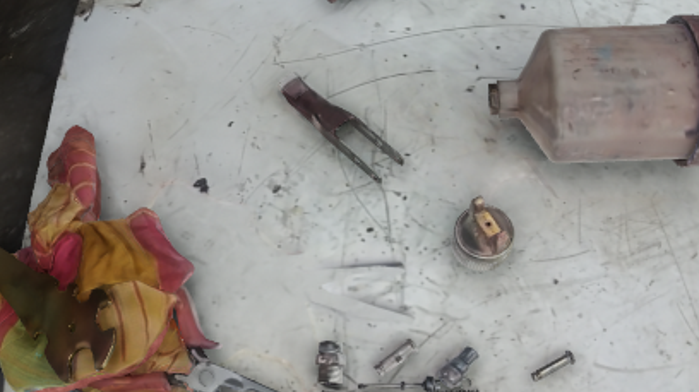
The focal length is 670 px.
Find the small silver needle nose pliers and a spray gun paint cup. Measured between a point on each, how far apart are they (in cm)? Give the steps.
Small silver needle nose pliers: pixel (220, 377), depth: about 33.5 cm
Spray gun paint cup: pixel (609, 113), depth: about 36.2 cm
Difference in the image plane: about 25.7 cm
Depth difference = 36.2 - 33.5 = 2.7 cm
Distance = sqrt(difference in the image plane^2 + depth difference^2) = sqrt(25.7^2 + 2.7^2) = 25.8 cm
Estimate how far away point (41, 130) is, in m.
0.443
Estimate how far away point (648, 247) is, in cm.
38.9
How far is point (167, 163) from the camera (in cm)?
42.4
